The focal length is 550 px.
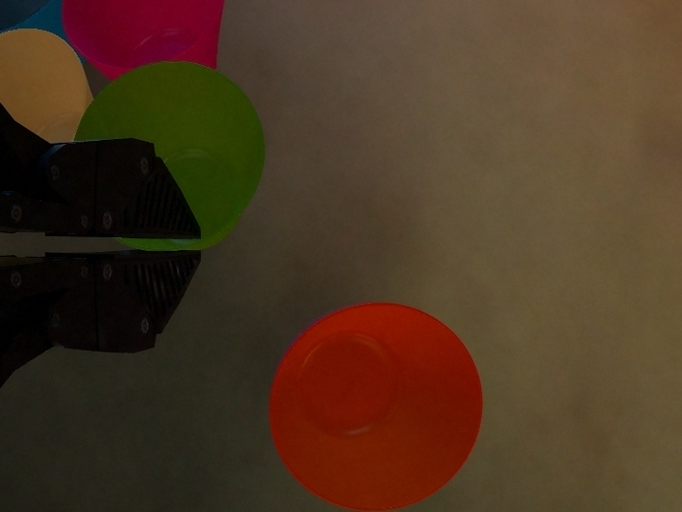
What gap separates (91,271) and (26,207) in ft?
0.103

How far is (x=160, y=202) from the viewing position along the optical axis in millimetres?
170

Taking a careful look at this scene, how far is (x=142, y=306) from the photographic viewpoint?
0.158m

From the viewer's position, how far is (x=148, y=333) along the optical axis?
6.37 inches

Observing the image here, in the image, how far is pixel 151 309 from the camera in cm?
16.4

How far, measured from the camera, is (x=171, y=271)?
17.9 cm

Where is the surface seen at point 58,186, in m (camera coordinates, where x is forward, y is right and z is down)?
(0.114, -0.065, -0.014)

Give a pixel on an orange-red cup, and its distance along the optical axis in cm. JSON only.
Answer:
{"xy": [360, 374], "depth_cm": 27.4}

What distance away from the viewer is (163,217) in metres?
0.173

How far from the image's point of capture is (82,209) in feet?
0.405

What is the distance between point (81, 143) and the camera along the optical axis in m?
0.123

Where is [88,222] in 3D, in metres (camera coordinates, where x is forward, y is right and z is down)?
(0.126, -0.063, -0.007)
